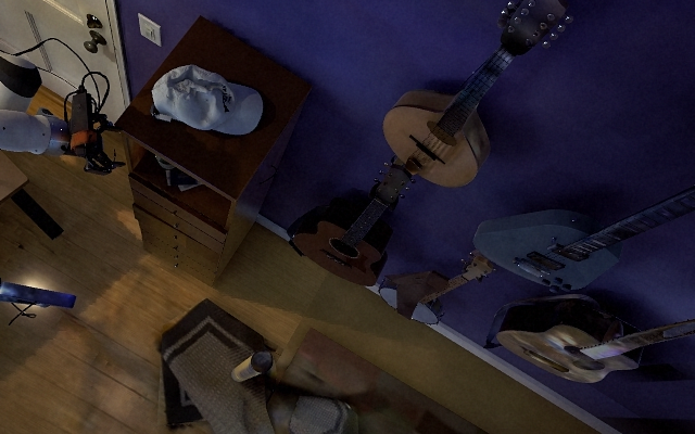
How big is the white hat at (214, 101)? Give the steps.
Actual size ≈ 28.6 cm
Endpoints: (153, 87), (262, 112)
Size in the image = √((262 - 153)² + (112 - 87)²) = 112 px
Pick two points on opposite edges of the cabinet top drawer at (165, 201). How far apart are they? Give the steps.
Actual size ≈ 36.1 cm
Endpoints: (128, 178), (225, 238)
Size in the image = √((225 - 128)² + (238 - 178)²) = 114 px
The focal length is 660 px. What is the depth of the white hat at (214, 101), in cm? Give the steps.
Depth = focal length · actual size / size in the image = 660 · 28.6 / 112 = 168.5 cm
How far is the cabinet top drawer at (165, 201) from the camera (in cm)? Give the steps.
Depth = focal length · actual size / size in the image = 660 · 36.1 / 114 = 209.0 cm
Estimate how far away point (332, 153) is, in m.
2.229
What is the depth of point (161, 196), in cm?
209.1
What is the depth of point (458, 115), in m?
1.440
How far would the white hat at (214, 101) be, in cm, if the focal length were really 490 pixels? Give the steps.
Depth = focal length · actual size / size in the image = 490 · 28.6 / 112 = 125.1 cm
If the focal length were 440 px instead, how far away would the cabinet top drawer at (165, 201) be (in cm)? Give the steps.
Depth = focal length · actual size / size in the image = 440 · 36.1 / 114 = 139.3 cm
